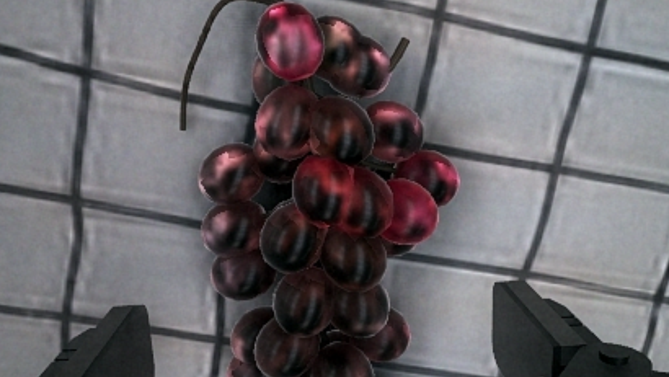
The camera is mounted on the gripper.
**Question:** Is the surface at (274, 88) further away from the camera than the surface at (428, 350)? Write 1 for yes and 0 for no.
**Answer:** 0

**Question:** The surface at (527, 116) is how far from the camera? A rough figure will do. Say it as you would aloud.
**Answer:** Seven inches.

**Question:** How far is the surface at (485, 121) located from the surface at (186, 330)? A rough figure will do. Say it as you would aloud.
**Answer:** Five inches.

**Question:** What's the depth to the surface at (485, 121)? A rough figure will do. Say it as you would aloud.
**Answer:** Seven inches.

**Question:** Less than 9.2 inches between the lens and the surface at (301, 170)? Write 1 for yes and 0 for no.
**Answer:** 1

